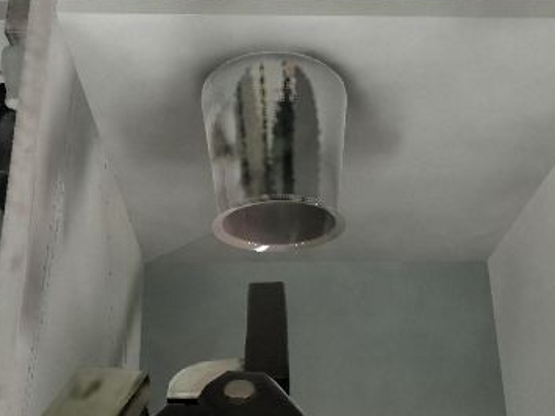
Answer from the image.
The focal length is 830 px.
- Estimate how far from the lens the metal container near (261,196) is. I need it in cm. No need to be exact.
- 32 centimetres
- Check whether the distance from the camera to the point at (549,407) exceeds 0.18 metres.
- yes
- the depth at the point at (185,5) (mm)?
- 322 millimetres
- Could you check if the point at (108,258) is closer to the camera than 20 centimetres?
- no
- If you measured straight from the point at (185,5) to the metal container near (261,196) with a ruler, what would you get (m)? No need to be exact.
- 0.08 metres
